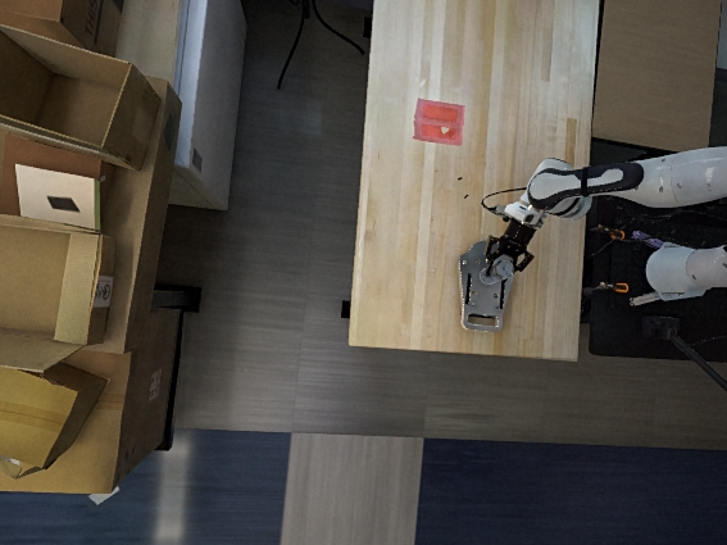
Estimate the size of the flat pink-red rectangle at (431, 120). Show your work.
True span ≈ 21.3 cm
Opposite edges: (405, 117), (471, 126)
Apparent span = sqrt((471 - 405)^2 + (126 - 117)^2) = 67 px
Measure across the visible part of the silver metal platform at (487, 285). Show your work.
True span ≈ 17.0 cm
Opposite edges: (459, 288), (511, 284)
Apparent span = sqrt((511 - 459)^2 + (288 - 284)^2) = 52 px
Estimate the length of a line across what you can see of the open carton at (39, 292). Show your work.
True span ≈ 31.8 cm
Opposite edges: (29, 370), (49, 220)
Apparent span = sqrt((49 - 29)^2 + (370 - 220)^2) = 151 px
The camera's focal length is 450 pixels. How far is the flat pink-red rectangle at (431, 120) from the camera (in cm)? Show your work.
Distance = focal length * true span / apparent span = 450 * 21.3 / 67 = 143.1 cm
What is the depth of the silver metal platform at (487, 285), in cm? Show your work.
Distance = focal length * true span / apparent span = 450 * 17.0 / 52 = 147.1 cm
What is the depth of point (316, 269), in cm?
205.0
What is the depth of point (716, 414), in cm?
238.6
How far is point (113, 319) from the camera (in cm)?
110.8
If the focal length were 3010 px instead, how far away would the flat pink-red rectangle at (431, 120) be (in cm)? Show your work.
Distance = focal length * true span / apparent span = 3010 * 21.3 / 67 = 956.9 cm
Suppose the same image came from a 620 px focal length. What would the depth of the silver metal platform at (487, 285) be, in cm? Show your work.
Distance = focal length * true span / apparent span = 620 * 17.0 / 52 = 202.7 cm
